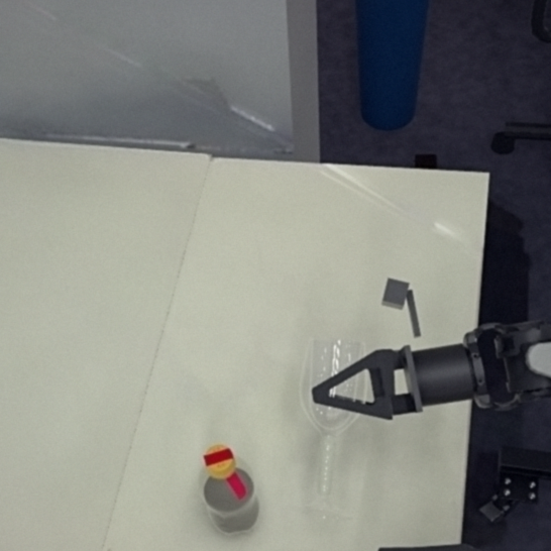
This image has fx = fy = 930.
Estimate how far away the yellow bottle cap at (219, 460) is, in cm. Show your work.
Physical size ~ 3.1 cm
Edges: (215, 446), (224, 475)
Apparent size = sqrt((224 - 215)**2 + (475 - 446)**2) = 30 px
Distance from the camera = focal length * physical size / apparent size = 930 * 3.1 / 30 = 96.1 cm
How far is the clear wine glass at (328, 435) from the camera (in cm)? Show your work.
Physical size ~ 17.7 cm
Edges: (322, 517), (337, 339)
Apparent size = sqrt((337 - 322)**2 + (517 - 339)**2) = 179 px
Distance from the camera = focal length * physical size / apparent size = 930 * 17.7 / 179 = 92.0 cm
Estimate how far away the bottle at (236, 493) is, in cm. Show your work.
Physical size ~ 5.5 cm
Edges: (205, 503), (255, 488)
Apparent size = sqrt((255 - 205)**2 + (503 - 488)**2) = 52 px
Distance from the camera = focal length * physical size / apparent size = 930 * 5.5 / 52 = 98.4 cm
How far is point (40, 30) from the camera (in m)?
1.380
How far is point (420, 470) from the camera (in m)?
1.066
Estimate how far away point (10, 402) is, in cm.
120.0
